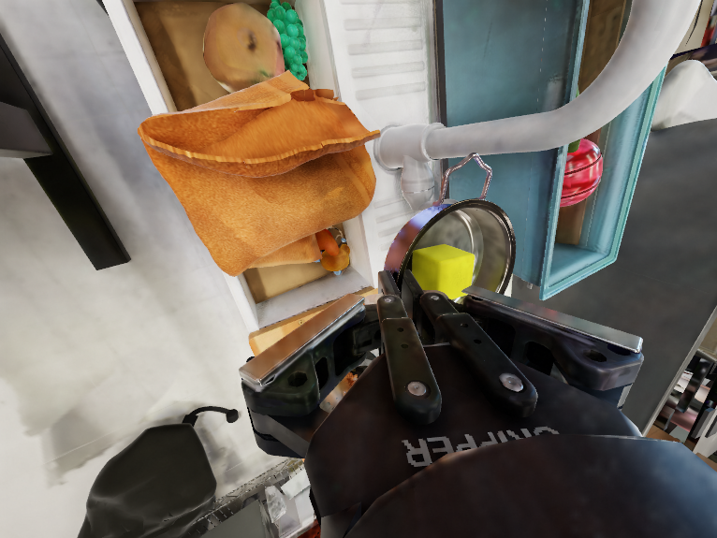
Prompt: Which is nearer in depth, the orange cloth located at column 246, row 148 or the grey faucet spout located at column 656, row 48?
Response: The nearer one is the grey faucet spout.

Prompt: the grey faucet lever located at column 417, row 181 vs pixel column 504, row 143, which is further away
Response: The grey faucet lever located at column 417, row 181 is more distant.

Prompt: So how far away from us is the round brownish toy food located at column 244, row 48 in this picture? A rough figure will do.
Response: I'd say 25 cm.

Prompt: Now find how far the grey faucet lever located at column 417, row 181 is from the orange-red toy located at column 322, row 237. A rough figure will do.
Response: approx 15 cm

